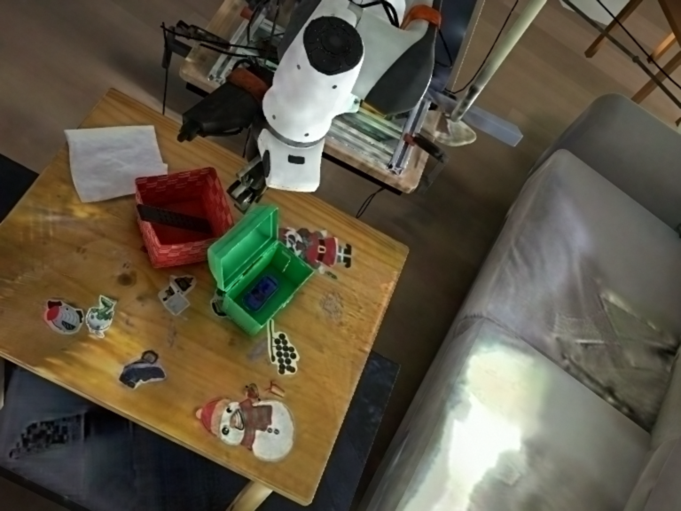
farther from camera (point (136, 2) vs the green box seen at (245, 245)): point (136, 2)
point (270, 305) observed depth: 1.23 meters
the remote control seen at (166, 217) camera depth: 1.16 meters
3D dist the remote control seen at (166, 217) to the white paper sheet seen at (98, 174): 0.17 meters
true distance the toy car seen at (254, 304) to point (136, 2): 1.84 meters
lens-to-white paper sheet seen at (98, 174) distance: 1.24 meters
estimated 3D distance, point (285, 424) to point (168, 155): 0.50 meters
point (196, 404) z-depth: 1.12 meters
